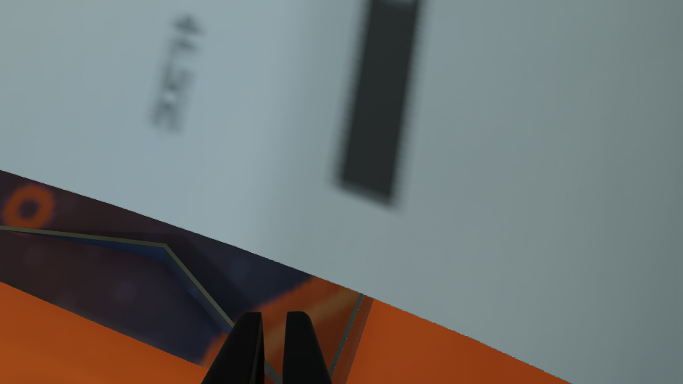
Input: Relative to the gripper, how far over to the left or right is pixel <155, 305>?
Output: 1.3 inches to the left
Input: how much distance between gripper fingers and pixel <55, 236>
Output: approx. 3.2 inches
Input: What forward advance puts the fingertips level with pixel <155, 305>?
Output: approx. 1.5 inches
